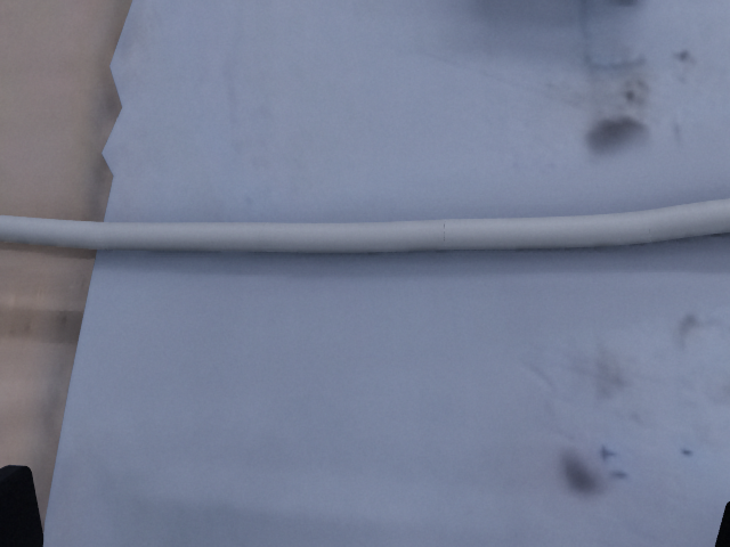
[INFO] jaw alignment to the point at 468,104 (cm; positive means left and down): (-1.9, -2.1)
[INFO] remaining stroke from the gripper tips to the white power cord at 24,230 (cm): 12.4
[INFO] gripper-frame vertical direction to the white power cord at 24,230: down
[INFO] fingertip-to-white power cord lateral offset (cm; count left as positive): 10.1
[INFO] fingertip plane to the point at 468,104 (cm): 13.3
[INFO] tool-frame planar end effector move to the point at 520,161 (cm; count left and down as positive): (-3.2, -1.1)
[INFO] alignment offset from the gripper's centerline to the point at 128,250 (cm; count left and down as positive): (7.1, 1.6)
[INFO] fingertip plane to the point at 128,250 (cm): 11.9
